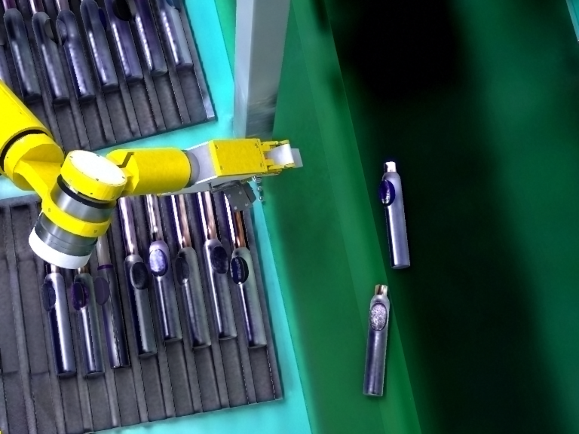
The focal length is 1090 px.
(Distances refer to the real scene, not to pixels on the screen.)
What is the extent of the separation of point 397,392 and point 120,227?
44.0 centimetres

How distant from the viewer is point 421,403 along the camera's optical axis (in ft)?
4.848

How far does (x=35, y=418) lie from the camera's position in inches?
56.29

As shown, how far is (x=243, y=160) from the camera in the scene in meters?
1.211

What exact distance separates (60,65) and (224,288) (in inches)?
15.52

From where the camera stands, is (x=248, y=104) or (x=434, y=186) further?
(x=434, y=186)

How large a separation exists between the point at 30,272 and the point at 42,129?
0.401m

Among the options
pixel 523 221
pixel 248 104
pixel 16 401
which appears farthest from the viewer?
pixel 523 221

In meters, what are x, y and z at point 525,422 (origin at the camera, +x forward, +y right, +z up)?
(1.477, 0.320, -0.278)

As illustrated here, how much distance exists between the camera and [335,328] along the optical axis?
1.497 metres

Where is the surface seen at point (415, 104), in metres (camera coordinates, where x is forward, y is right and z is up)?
(1.581, 0.182, 0.163)

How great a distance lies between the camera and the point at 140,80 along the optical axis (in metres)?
1.557

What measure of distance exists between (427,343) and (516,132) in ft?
1.097

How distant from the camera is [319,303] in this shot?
1.505 meters

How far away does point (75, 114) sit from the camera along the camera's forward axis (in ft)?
5.024

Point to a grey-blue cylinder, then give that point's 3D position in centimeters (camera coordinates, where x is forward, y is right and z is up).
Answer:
(171, 18), at (155.3, -16.8, 28.3)

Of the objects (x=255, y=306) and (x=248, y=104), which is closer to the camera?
(x=248, y=104)

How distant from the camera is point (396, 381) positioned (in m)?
1.483
